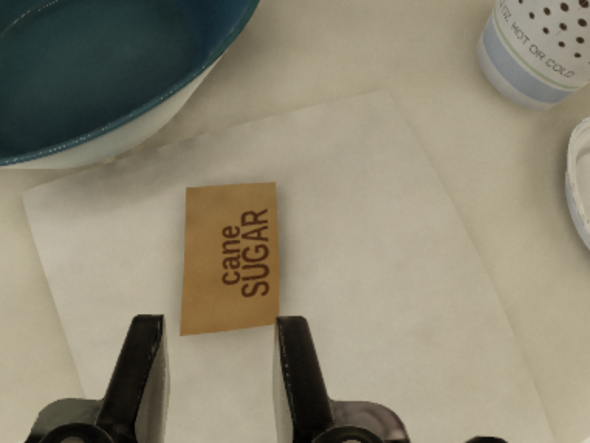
Query: Depth difference? the blue bowl at [47, 45] vs. the sugar packet at [220, 256]. Report lengths in m. A rough figure will do. Number only.
Result: 0.03
Query: Which is further off, the point at [234, 339] or the point at [310, 168]?
Result: point at [310, 168]
Query: Which is nearer to the camera, would you say: the point at [271, 282] or the point at [102, 51]?
Result: point at [271, 282]
